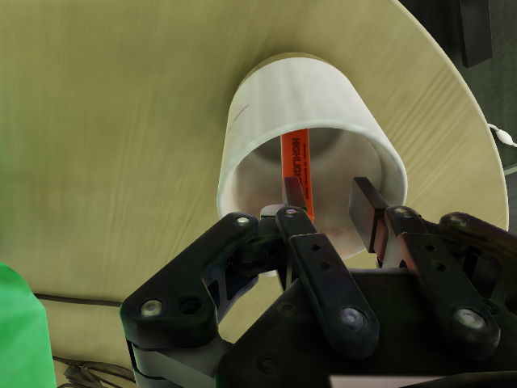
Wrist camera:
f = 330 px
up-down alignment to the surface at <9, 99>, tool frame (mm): up 32
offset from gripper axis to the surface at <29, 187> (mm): left 232; down 45
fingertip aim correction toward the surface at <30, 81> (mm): left 192; up 45
